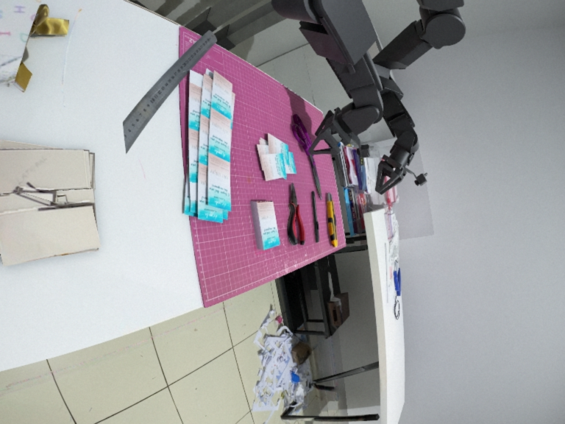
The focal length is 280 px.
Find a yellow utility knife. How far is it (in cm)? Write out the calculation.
Pixel: (331, 227)
Opposite edges: (329, 192), (333, 247)
Size in the image = sqrt((333 - 329)^2 + (247 - 192)^2) = 55 px
Real size ≈ 15.4 cm
Depth = focal length * real size / size in the image = 280 * 15.4 / 55 = 78.4 cm
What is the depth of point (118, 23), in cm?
27.3
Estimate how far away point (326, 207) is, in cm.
77.1
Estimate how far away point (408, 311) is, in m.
1.722
